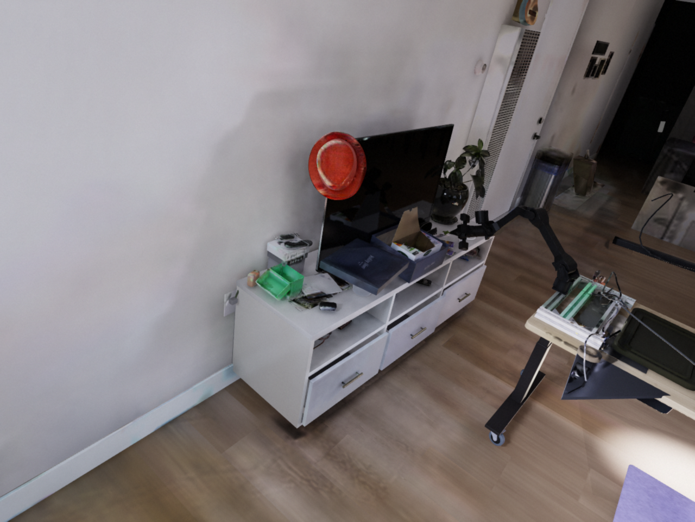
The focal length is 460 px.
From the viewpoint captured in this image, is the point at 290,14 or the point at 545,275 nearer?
the point at 290,14

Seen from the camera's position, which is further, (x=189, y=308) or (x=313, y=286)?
(x=313, y=286)

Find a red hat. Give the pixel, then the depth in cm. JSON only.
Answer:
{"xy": [344, 158], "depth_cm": 173.2}

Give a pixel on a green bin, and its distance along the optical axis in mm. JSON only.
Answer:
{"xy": [289, 279], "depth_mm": 1971}

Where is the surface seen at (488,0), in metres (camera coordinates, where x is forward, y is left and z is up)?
(2.610, -0.797, 1.464)

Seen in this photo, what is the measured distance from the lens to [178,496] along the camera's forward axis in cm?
172.0

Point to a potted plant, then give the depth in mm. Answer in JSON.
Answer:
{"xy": [453, 190], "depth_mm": 2696}

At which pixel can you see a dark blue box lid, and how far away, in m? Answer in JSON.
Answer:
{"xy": [352, 265], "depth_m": 1.916}

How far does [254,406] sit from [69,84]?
4.955 feet

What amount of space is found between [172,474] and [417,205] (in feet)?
5.547

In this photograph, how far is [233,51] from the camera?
1460 millimetres

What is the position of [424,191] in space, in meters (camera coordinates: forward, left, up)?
(2.493, -0.416, 0.372)

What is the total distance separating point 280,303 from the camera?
1861 mm

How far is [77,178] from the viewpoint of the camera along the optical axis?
1.252 m

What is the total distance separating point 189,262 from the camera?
1700 millimetres

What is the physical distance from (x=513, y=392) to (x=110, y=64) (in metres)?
2.154

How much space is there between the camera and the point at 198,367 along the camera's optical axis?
2.003 m

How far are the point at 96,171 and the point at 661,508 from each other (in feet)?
8.404

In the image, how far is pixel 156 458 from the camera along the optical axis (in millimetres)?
1834

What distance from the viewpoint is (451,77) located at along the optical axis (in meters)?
2.654

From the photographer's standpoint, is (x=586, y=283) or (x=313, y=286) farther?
(x=586, y=283)
